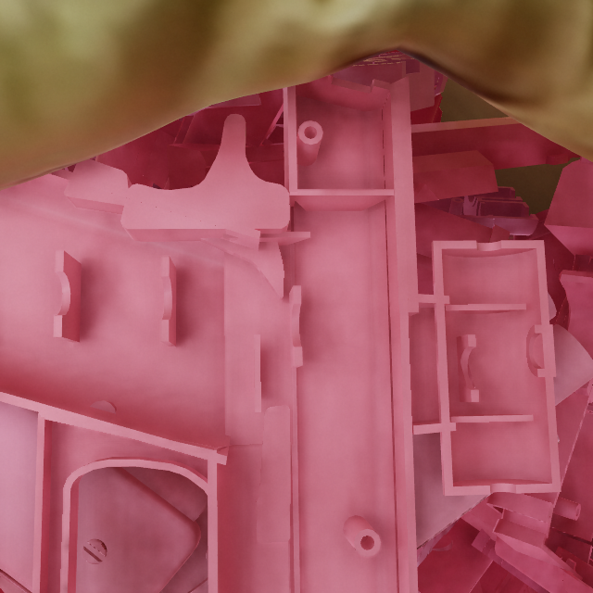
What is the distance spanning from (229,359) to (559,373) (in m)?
0.066

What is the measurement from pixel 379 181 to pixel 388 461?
0.054 metres

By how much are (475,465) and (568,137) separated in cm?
6.4

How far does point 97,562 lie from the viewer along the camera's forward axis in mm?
128

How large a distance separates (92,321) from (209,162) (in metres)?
0.065

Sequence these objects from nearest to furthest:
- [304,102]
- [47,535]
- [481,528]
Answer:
1. [47,535]
2. [304,102]
3. [481,528]

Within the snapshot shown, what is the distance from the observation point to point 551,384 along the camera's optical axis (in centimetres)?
12.3

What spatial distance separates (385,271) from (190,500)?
0.058m

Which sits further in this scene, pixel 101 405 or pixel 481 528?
pixel 481 528

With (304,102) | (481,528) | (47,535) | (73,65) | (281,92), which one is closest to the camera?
(73,65)

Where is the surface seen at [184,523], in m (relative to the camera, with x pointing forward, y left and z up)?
(0.130, 0.021, -0.042)

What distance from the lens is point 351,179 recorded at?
13.7 cm

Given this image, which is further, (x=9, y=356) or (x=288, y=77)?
(x=9, y=356)

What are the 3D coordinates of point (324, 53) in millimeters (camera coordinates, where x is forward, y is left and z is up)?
(94, -4, 33)

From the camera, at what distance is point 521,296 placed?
13.0 centimetres

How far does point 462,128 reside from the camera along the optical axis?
214 millimetres

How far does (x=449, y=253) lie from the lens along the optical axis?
12.9cm

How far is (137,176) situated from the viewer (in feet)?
0.731

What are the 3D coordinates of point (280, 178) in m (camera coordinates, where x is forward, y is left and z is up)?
(0.187, 0.004, 0.032)

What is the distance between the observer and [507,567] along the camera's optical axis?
0.723 ft

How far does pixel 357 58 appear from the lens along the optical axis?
0.097m

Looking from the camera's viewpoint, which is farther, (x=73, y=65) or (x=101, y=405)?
(x=101, y=405)
